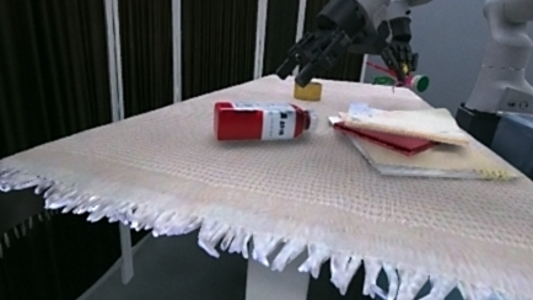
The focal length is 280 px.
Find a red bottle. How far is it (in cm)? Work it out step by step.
Location: (243, 126)
Endpoints: (213, 121), (310, 121)
Apparent span = 310 - 213 = 97 px
Physical span ≈ 17.5 cm
Distance = focal length · physical span / apparent span = 280 · 17.5 / 97 = 50.5 cm
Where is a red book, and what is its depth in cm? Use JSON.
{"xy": [418, 148], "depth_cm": 47.0}
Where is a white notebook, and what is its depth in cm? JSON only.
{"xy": [389, 122], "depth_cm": 56.2}
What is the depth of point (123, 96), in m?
0.905
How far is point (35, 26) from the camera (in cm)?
61.5
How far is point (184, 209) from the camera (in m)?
0.290
